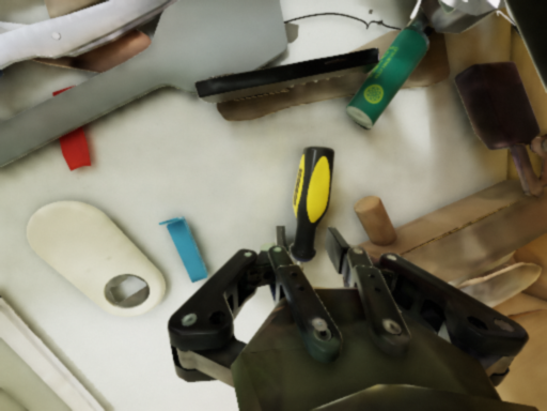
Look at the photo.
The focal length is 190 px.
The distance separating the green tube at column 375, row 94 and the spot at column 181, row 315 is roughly 18.0 cm.
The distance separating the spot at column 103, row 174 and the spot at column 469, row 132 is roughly 33.0 cm.
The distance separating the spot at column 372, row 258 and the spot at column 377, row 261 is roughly 0.4 cm.
